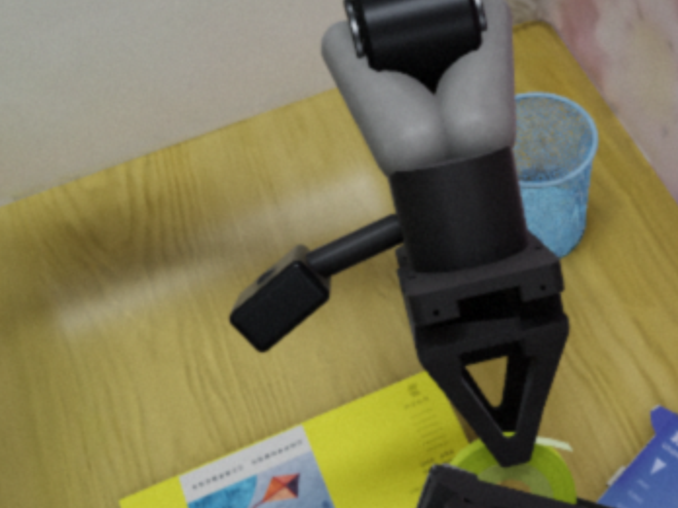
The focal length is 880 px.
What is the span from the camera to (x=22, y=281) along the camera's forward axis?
0.778 meters

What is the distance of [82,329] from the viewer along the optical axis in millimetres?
738

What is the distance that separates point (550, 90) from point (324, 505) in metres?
0.428

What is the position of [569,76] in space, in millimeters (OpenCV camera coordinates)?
(210, -161, 808)

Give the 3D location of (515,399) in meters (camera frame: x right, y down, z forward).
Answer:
(0.089, 0.074, 0.436)

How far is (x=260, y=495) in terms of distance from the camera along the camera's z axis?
615 mm

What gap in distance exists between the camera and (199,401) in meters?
0.680

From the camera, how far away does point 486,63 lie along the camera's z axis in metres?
0.386

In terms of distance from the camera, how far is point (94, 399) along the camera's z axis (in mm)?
698

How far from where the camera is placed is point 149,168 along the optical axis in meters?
0.828

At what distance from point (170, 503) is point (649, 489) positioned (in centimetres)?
33.2

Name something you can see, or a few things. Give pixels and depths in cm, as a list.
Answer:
- blue pencil cup [565,240]: 67.9 cm

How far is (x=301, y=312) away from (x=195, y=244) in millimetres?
394

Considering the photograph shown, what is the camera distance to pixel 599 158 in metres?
0.748
